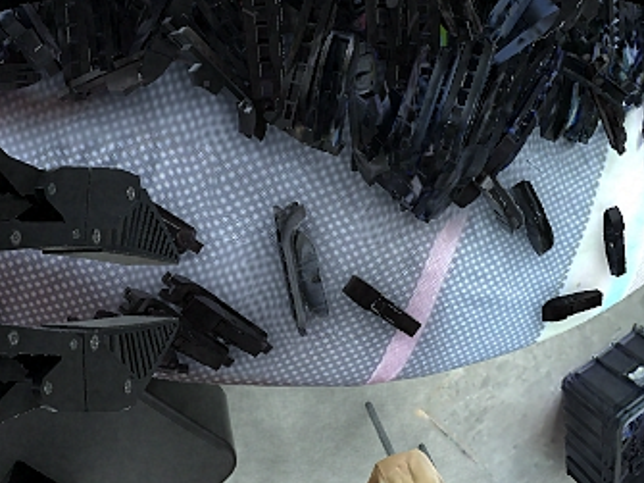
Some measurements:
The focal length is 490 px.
wrist cam: the spot at (439, 212) above or below the jaws' center line, how far
[centimeters] Use signs: + is down.
-4.6

how much do i slide the jaws over and up or down so they're lined up on the black plastic component @ (354, 285)
[centimeters] Positive means right and down.
+8.8, -0.4

What's the spacing between the jaw tips and the black plastic strip @ (487, 104) (centimeters)?
19.4

Lining up with the dark plastic strip @ (285, 220) — what's the left/right and up/down move for the gripper (centimeters)? Count right and down as positive.
+5.2, -3.7

Distance the end effector must still advance to draw level with the spot at (439, 212) (centimeters)?
8.2

what sideways move puts the gripper in line with the spot at (252, 79) (centimeters)? Use signs: + is right.
+4.3

In the wrist camera image, what side-to-side and up-down translation aligns the tool tip with the spot at (544, 118) (centimeters)? Positive means right and down.
+20.9, -10.8

